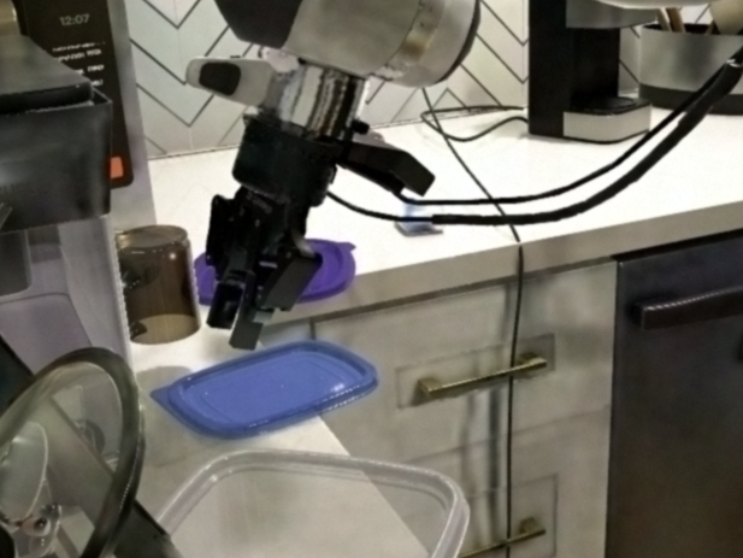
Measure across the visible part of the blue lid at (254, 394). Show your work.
Real span ≈ 16.0 cm
Edges: (177, 420), (363, 358)
Apparent span = √((363 − 177)² + (420 − 358)²) = 196 px
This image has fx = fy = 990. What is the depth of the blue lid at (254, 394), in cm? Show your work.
Distance from the camera = focal length × real span / apparent span = 990 × 16.0 / 196 = 80.8 cm
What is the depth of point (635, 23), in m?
1.433
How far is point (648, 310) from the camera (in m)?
1.169
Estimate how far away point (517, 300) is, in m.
1.098
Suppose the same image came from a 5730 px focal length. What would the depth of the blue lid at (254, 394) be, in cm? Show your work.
Distance from the camera = focal length × real span / apparent span = 5730 × 16.0 / 196 = 467.8 cm
